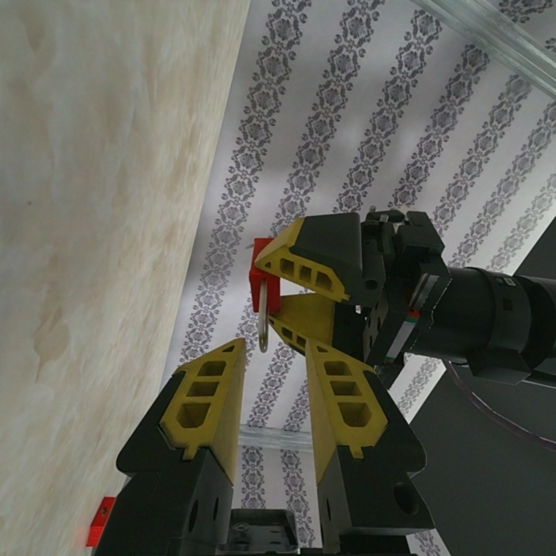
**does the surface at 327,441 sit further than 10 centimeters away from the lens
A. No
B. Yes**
A.

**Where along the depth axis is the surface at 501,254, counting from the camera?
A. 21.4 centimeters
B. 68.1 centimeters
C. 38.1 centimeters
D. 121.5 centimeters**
B.

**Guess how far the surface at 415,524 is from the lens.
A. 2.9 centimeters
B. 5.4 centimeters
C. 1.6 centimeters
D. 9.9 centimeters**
B.

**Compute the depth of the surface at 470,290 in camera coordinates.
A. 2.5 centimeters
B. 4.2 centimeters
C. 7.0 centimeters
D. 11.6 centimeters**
D.

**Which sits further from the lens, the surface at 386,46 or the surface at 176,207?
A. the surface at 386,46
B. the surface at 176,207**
A.

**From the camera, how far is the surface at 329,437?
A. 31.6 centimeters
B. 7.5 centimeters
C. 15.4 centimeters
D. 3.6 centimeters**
B.

